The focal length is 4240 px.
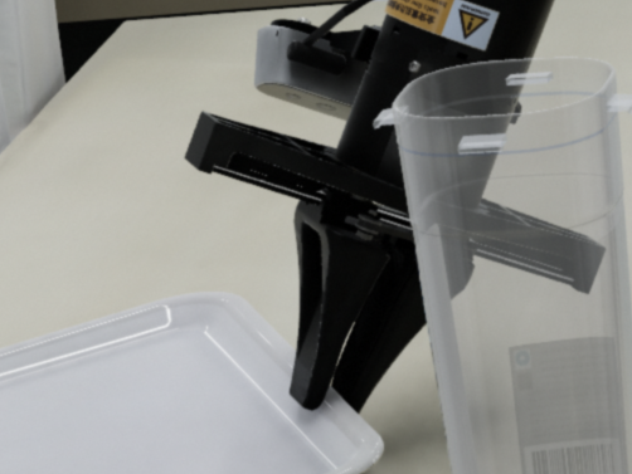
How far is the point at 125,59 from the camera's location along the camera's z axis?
228.1 centimetres

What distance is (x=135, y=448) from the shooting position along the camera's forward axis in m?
1.618

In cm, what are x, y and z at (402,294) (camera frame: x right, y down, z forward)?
(3.2, 2.2, 157.8)

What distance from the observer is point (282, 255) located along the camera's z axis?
6.190 ft

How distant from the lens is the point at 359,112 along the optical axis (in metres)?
1.575

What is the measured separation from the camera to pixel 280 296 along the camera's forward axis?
1829 millimetres

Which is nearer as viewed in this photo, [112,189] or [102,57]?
[112,189]

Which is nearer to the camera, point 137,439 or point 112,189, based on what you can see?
point 137,439

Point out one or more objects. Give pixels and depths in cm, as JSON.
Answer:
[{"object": "clear container", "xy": [538, 249], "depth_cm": 142.6}, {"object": "white tray", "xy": [45, 472], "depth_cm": 161.5}]

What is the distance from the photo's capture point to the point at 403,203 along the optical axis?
1.558 metres

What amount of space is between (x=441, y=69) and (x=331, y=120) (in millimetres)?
549

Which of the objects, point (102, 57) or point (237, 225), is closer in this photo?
point (237, 225)

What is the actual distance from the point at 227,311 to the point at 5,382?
95mm

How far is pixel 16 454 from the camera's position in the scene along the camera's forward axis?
1.641m

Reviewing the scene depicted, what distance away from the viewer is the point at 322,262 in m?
1.572

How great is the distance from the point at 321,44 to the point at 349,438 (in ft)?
0.556

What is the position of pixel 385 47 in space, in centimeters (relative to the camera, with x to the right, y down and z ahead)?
(2.6, -7.0, 157.0)

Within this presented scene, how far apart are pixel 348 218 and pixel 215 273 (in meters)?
0.304
